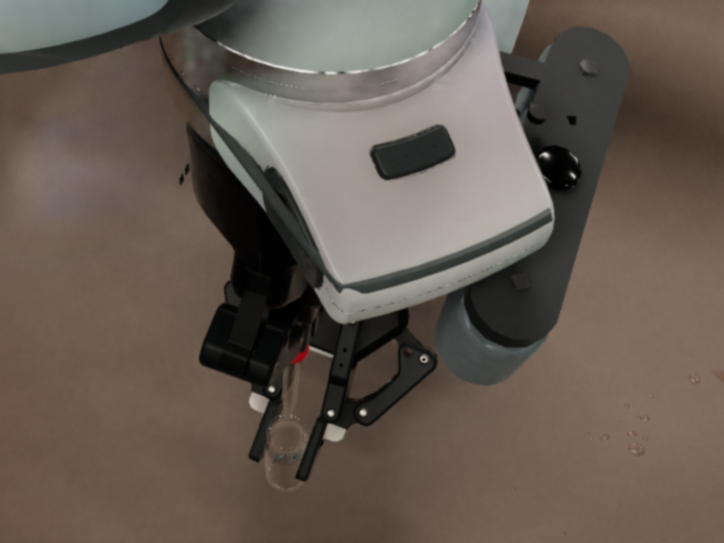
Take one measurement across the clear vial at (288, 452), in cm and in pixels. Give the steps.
Physical span: about 2.3 cm
Endpoints: (264, 451), (303, 454)
Span in the image = sqrt((303 - 264)^2 + (454 - 451)^2) = 39 px
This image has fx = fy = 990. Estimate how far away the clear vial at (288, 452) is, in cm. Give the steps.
Distance from the camera = focal length * physical span / span in the image = 990 * 2.3 / 39 = 58.4 cm
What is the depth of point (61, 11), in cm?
18.6
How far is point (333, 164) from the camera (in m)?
0.244
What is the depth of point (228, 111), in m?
0.250
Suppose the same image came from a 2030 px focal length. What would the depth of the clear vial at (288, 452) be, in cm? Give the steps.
Distance from the camera = focal length * physical span / span in the image = 2030 * 2.3 / 39 = 119.7 cm
